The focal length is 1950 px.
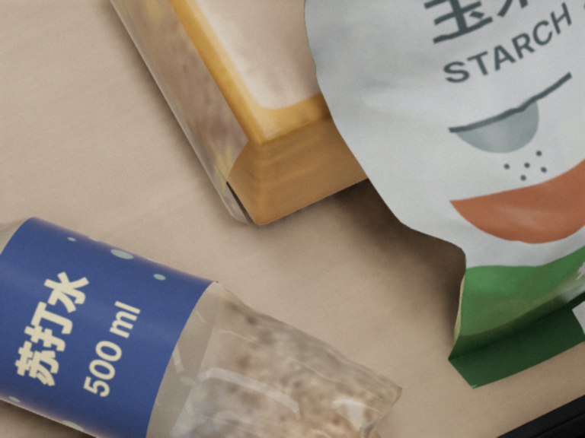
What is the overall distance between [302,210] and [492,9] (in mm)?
129

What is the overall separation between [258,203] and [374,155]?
64 millimetres

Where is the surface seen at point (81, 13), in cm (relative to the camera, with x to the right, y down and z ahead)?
(-7.8, -7.6, 72.6)

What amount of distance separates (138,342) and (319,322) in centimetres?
9.0

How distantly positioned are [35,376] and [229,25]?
0.13 meters

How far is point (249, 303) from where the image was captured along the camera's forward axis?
685mm

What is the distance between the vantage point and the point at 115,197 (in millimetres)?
699

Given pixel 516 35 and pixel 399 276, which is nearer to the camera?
pixel 516 35

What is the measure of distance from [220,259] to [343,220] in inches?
1.83

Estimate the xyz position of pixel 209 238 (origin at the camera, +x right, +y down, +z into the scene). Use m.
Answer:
(-0.030, 0.007, 0.693)

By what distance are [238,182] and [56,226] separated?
0.07m

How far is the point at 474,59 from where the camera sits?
0.60 metres

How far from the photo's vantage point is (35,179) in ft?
2.30

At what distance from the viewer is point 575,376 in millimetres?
677

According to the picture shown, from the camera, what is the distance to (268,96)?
0.63m

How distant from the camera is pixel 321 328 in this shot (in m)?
0.68

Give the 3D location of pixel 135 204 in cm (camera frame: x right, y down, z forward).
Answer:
(-5.6, -0.5, 69.8)

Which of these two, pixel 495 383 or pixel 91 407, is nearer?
pixel 91 407

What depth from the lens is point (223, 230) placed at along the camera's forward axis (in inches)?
27.35

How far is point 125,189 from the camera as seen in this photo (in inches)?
27.55

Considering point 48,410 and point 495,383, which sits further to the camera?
point 495,383
